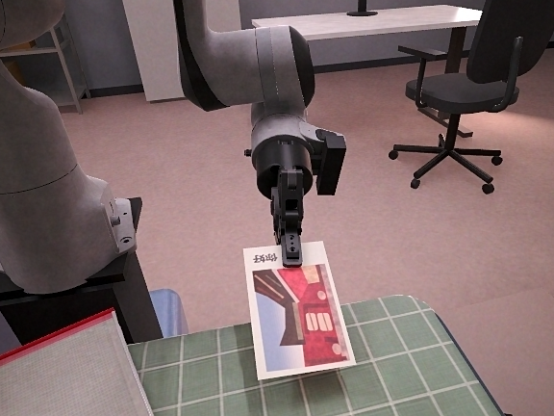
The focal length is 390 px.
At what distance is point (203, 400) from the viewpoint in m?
0.387

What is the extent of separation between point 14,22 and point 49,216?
0.693 feet

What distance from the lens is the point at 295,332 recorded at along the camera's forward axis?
38.7 centimetres

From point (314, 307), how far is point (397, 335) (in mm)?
106

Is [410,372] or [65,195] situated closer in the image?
[410,372]

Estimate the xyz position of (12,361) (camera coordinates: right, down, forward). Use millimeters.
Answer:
(-285, 166, 438)

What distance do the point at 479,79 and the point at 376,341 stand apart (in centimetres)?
167.7

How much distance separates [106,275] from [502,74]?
1893 mm

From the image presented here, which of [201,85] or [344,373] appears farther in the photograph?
[201,85]

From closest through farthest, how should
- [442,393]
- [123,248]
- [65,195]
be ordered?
[442,393] → [65,195] → [123,248]

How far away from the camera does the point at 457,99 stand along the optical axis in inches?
72.05

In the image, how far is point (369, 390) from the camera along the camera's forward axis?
15.02 inches

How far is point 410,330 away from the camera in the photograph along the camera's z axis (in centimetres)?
43.8

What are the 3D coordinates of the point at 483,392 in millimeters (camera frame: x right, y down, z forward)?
(199, 178, 372)

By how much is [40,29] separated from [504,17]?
1.715 m

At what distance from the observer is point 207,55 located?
0.499 m

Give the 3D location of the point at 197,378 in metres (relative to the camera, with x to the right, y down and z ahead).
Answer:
(-0.080, 0.174, 0.407)

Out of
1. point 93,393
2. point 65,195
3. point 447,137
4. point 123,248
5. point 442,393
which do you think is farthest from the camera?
point 447,137

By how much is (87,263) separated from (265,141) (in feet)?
0.936

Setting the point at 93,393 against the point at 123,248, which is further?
the point at 123,248

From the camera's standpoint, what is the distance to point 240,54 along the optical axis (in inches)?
19.69

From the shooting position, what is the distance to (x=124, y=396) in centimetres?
39.4

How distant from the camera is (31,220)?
0.478 metres
